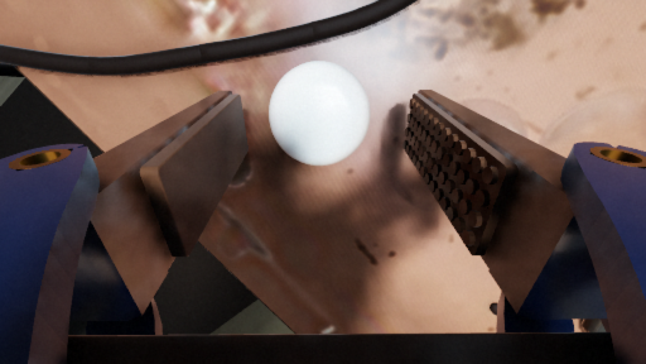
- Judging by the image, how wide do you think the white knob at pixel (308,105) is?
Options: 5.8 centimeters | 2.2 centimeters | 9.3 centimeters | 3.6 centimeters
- 3.6 centimeters
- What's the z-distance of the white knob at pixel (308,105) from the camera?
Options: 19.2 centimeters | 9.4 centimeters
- 9.4 centimeters
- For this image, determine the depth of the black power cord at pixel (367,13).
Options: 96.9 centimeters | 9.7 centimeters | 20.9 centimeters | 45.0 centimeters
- 9.7 centimeters
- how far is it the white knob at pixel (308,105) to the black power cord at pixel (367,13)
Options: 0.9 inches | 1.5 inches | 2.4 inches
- 1.5 inches
